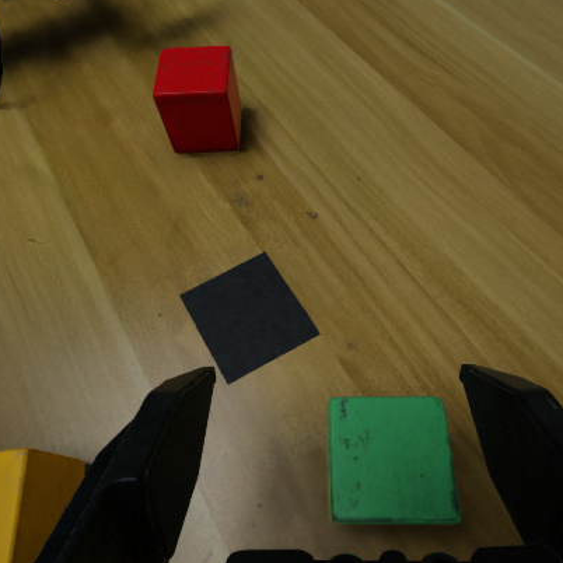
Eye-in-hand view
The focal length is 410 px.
In this photo, of the green block near (364,457) and the red block near (182,86), the one closer to the camera is the green block.
Measured across, the green block near (364,457) comes to 4.1 cm.
